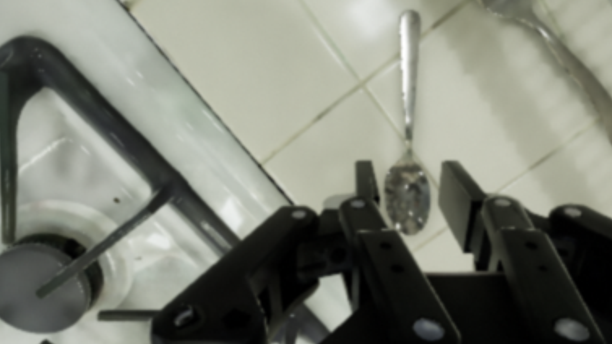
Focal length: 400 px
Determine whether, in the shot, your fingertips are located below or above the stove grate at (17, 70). Below
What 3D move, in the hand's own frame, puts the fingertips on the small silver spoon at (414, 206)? Right 22 millimeters, down 51 millimeters, forward 72 millimeters
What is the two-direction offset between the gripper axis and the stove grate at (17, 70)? Left 195 millimeters, up 36 millimeters
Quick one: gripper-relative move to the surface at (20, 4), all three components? Left 203 millimeters, up 67 millimeters, forward 86 millimeters
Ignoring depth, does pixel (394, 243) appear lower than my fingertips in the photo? Yep
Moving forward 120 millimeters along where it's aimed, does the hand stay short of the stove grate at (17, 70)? Nope
